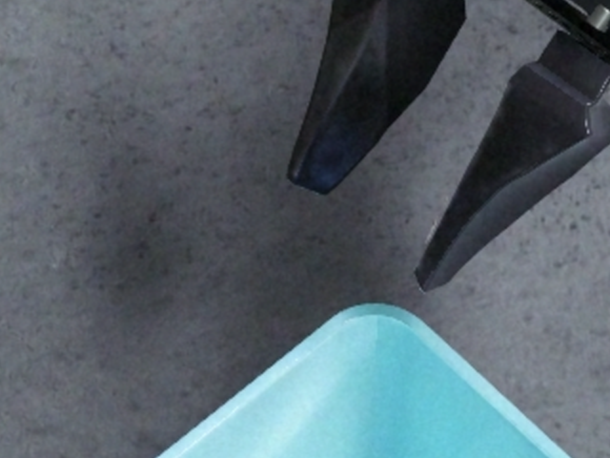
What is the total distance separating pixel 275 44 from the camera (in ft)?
3.811

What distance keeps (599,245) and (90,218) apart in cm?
16.5

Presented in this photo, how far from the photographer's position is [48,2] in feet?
3.839

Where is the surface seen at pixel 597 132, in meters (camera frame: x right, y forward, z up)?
(0.076, 0.904, 0.025)

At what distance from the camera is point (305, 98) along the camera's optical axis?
1.149 metres

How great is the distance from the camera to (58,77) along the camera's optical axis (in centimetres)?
115.2

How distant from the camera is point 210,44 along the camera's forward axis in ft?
3.810

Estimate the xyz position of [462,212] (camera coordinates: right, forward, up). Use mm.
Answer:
(42, 916, 4)

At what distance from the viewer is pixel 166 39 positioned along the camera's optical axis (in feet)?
3.813

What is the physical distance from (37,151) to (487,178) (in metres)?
0.261

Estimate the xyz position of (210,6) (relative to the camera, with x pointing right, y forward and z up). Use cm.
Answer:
(-3.2, 117.1, 7.5)

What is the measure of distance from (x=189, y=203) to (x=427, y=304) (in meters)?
0.086

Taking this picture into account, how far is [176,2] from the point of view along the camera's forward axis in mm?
1171

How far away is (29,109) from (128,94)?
1.31 inches

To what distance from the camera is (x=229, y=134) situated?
114.0 centimetres

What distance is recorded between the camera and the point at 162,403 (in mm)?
1080
